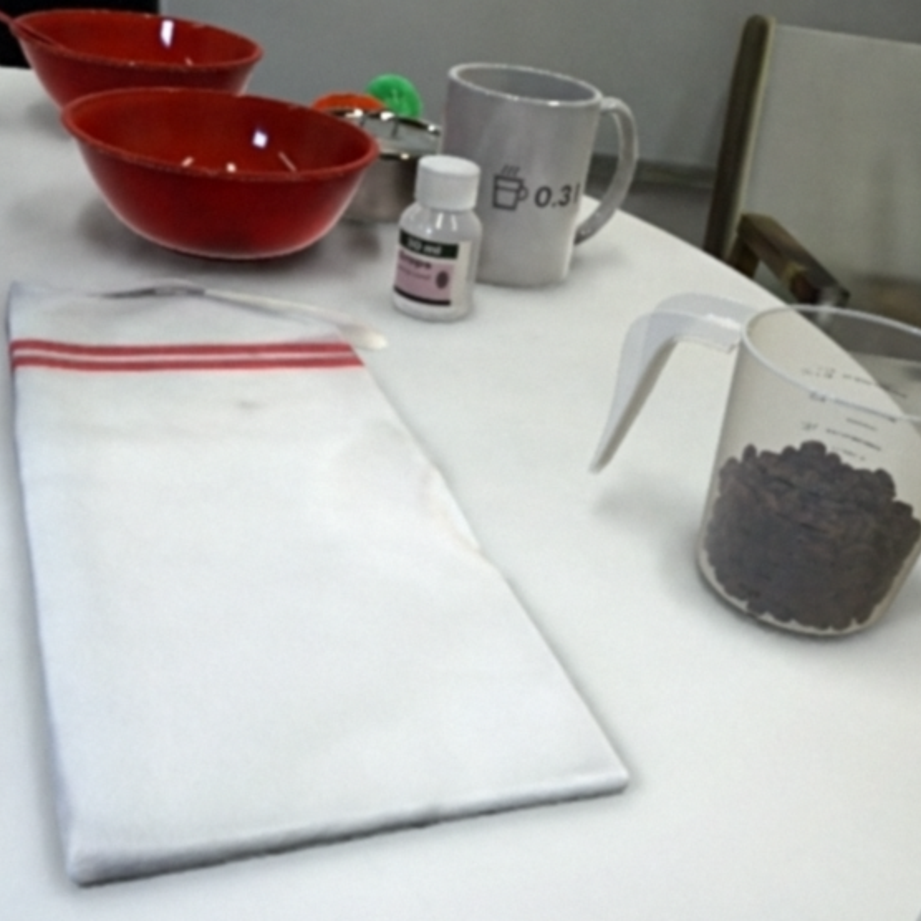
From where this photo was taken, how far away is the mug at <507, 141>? Approximately 21.6 inches
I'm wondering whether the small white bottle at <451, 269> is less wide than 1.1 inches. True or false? False
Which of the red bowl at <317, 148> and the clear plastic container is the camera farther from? The red bowl
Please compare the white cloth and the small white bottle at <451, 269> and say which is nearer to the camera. The white cloth
